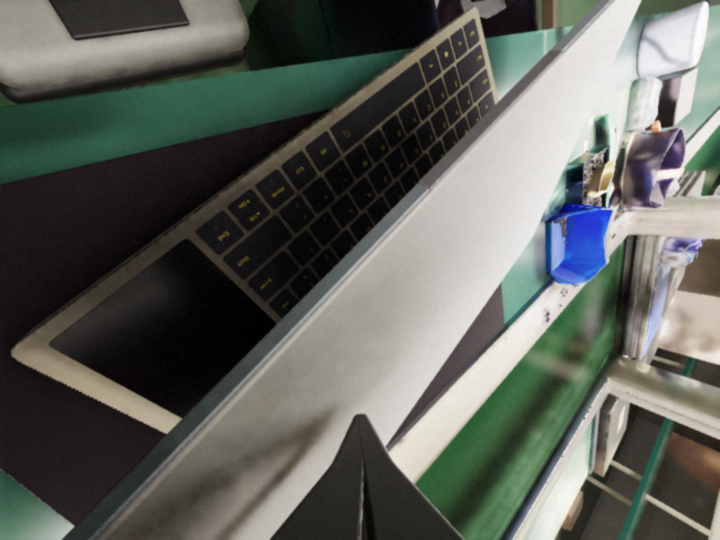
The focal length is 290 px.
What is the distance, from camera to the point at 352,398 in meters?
0.12

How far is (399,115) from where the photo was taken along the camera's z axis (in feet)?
0.67

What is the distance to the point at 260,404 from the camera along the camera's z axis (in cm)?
6.8

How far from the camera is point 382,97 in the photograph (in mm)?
192

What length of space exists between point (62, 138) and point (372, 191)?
15.8 centimetres

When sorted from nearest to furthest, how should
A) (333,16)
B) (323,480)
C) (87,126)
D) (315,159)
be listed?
(323,480)
(87,126)
(315,159)
(333,16)

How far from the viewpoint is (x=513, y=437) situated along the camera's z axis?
1.780 ft

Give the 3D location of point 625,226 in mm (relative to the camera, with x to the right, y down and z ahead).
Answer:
(589, -97, 635)

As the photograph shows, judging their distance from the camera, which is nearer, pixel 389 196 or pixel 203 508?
pixel 203 508

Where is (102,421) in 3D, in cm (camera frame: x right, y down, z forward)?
(-13.2, 7.8, 14.7)

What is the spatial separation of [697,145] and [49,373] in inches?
64.43

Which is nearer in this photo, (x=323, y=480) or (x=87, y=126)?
(x=323, y=480)

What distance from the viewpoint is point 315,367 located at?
3.18 inches

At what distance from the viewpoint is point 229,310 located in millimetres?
159

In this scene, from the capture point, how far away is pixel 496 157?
0.11 metres

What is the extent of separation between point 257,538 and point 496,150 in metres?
0.18

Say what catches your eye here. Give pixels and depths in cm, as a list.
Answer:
- blue screw bin [592, 228]: 42.8 cm
- dark tub [644, 184]: 52.7 cm
- laptop [605, 453]: 92.3 cm

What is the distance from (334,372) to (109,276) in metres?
0.11
